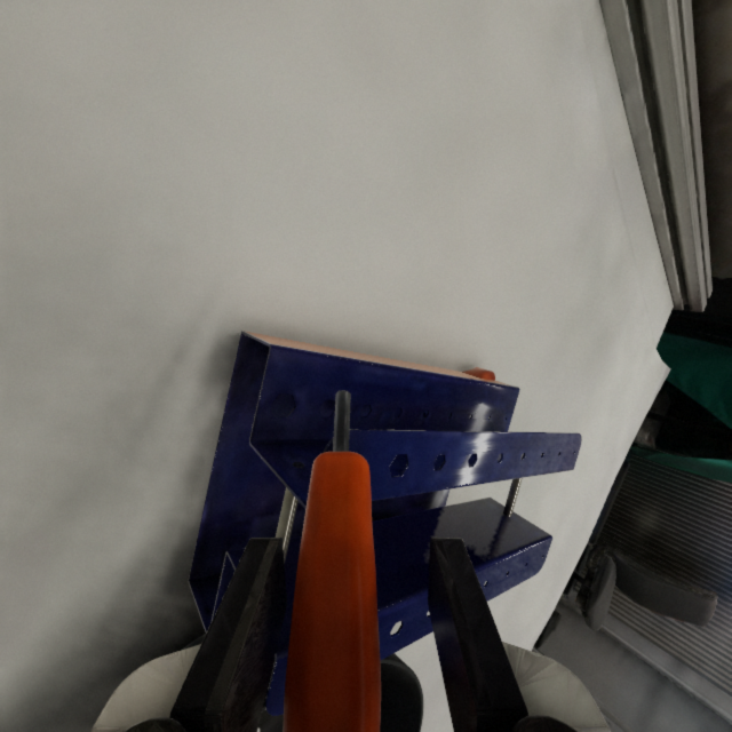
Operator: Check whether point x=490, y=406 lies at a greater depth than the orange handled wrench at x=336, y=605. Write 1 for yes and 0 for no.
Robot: 1
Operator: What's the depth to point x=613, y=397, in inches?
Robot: Roughly 19.1 in from the viewpoint.
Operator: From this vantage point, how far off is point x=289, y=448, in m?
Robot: The depth is 0.141 m.
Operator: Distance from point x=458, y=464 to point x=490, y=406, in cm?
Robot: It's about 10.4 cm.
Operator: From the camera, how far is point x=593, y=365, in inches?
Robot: Point x=593, y=365 sits about 16.3 in away.
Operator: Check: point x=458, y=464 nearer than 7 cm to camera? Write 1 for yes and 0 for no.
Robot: 0
